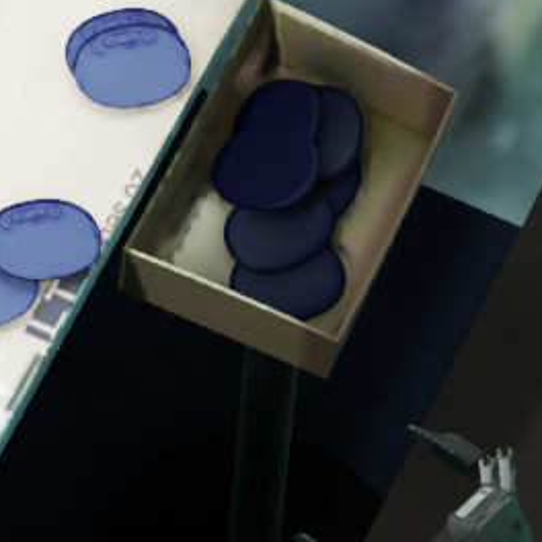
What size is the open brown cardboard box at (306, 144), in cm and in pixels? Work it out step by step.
Physical span ≈ 23.4 cm
Edges: (216, 332), (357, 39)
Apparent span = √((357 - 216)² + (332 - 39)²) = 325 px
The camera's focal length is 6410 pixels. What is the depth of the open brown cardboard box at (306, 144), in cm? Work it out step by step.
Depth = focal length × physical span / apparent span = 6410 × 23.4 / 325 = 461.5 cm
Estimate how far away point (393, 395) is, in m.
5.15
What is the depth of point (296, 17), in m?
4.53
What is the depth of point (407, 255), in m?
5.21
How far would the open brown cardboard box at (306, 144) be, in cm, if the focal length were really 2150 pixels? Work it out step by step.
Depth = focal length × physical span / apparent span = 2150 × 23.4 / 325 = 154.8 cm
